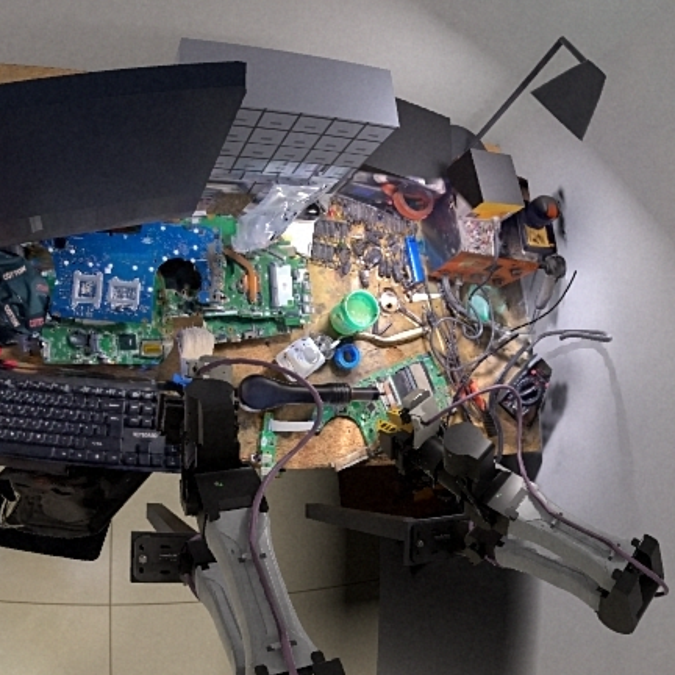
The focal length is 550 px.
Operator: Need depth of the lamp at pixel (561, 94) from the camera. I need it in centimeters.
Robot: 67.1 centimetres
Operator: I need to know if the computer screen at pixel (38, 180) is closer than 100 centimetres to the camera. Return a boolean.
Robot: true
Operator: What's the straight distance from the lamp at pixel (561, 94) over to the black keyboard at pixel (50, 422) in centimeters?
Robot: 84.5 centimetres
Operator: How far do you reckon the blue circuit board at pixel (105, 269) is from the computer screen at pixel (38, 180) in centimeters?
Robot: 24.6 centimetres
